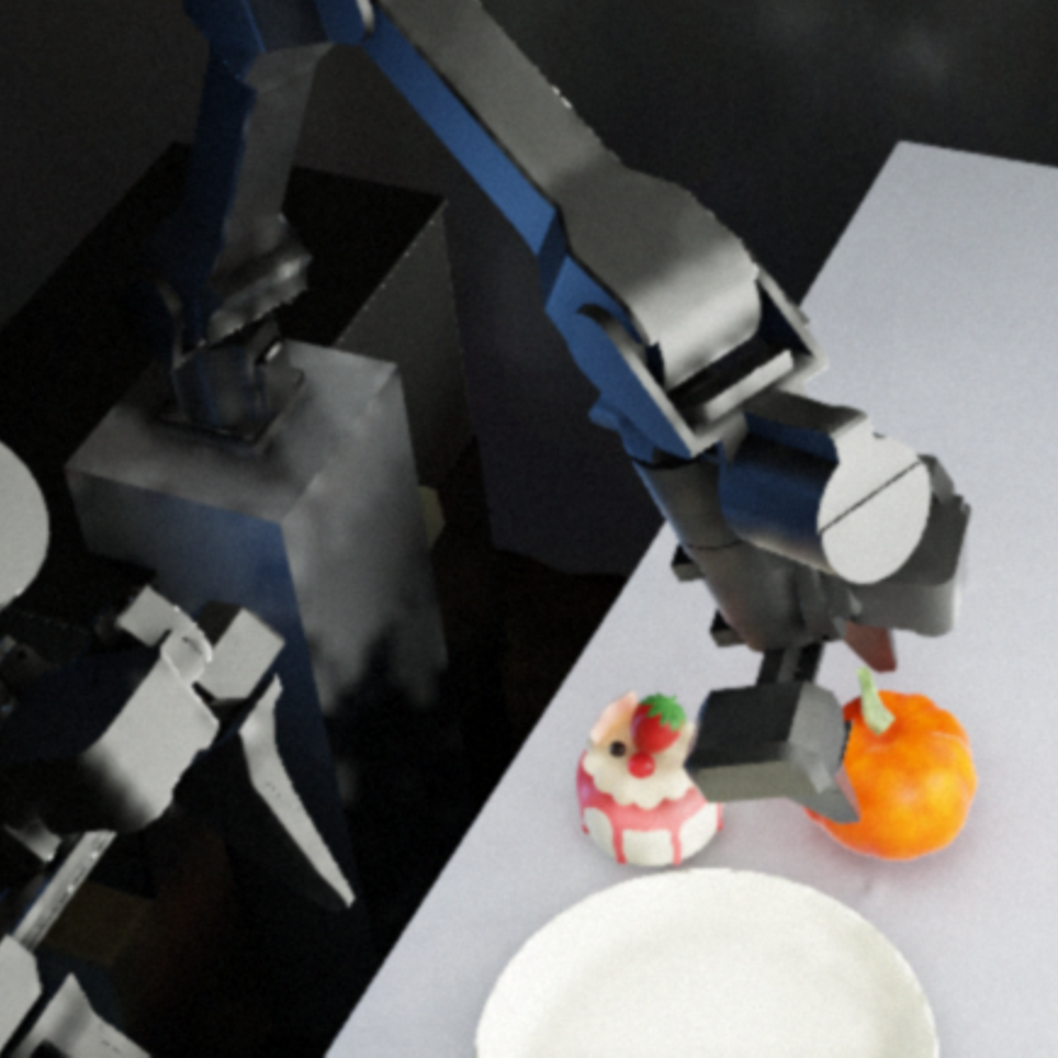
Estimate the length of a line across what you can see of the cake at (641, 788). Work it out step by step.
Actual span ≈ 7.9 cm
Edge pixels: (612, 700), (667, 862)
Span in pixels = √((667 - 612)² + (862 - 700)²) = 171 px
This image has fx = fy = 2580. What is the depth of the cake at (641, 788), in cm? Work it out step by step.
Distance from the camera = focal length · actual span / span in pixels = 2580 · 7.9 / 171 = 119.2 cm
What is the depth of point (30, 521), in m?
0.731
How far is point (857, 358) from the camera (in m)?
1.442
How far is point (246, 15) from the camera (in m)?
1.095
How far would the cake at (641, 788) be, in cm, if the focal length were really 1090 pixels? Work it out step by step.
Distance from the camera = focal length · actual span / span in pixels = 1090 · 7.9 / 171 = 50.4 cm
